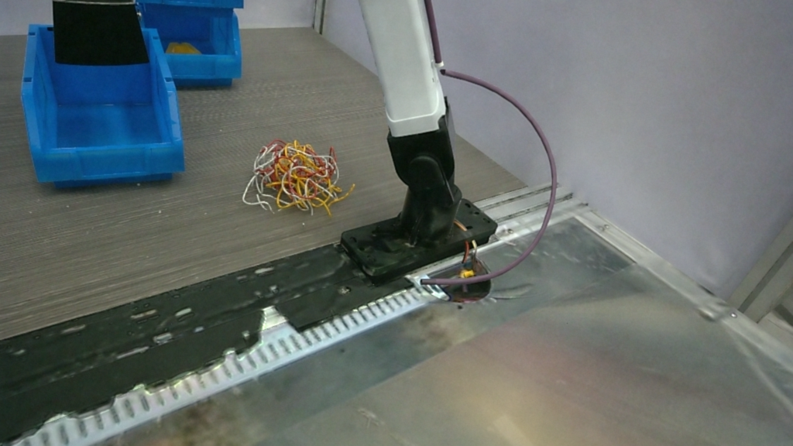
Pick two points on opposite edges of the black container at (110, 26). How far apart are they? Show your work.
True size ≈ 6.5 cm
Edge pixels: (97, 65), (99, 4)
Size in pixels = √((99 - 97)² + (65 - 4)²) = 61 px
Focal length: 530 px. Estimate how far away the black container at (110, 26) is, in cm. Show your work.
Distance from the camera = focal length · true size / size in pixels = 530 · 6.5 / 61 = 56.5 cm
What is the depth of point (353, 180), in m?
0.743
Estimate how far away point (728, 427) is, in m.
0.510
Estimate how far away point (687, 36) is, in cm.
65.3
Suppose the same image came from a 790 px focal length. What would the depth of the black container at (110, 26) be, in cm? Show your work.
Distance from the camera = focal length · true size / size in pixels = 790 · 6.5 / 61 = 84.2 cm
